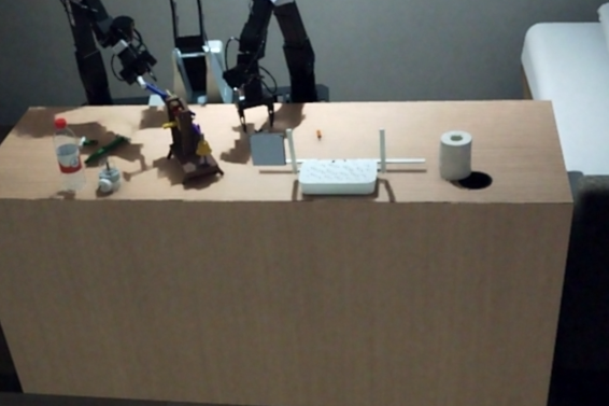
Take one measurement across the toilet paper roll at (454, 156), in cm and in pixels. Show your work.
Actual size ≈ 12.4 cm
Opposite edges: (454, 179), (455, 131)
Apparent size = √((455 − 454)² + (179 − 131)²) = 48 px
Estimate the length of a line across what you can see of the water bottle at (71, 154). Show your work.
Actual size ≈ 18.1 cm
Opposite edges: (68, 128), (76, 192)
Apparent size = √((76 − 68)² + (192 − 128)²) = 64 px
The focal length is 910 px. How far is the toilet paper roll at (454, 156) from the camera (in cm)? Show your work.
Depth = focal length × actual size / apparent size = 910 × 12.4 / 48 = 235.1 cm
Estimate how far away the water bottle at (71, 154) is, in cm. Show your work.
Depth = focal length × actual size / apparent size = 910 × 18.1 / 64 = 257.4 cm
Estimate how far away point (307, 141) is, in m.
2.58
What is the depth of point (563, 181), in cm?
228.0
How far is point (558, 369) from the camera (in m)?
2.65
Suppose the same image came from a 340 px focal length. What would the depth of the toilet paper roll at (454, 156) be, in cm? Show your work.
Depth = focal length × actual size / apparent size = 340 × 12.4 / 48 = 87.8 cm
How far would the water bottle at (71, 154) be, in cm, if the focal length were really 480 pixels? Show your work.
Depth = focal length × actual size / apparent size = 480 × 18.1 / 64 = 135.8 cm
